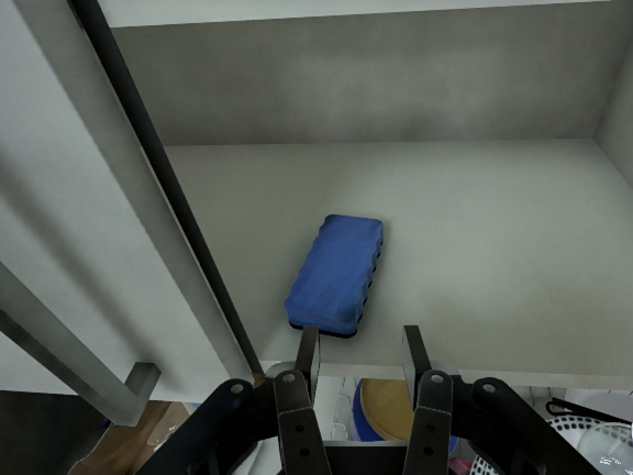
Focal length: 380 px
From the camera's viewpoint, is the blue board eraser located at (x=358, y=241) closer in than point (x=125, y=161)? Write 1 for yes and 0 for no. 0
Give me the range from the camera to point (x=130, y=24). 0.125 m
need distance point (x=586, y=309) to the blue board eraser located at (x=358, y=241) 0.173 m
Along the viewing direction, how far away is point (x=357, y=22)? 0.378 m
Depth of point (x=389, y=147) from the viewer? 0.450 m
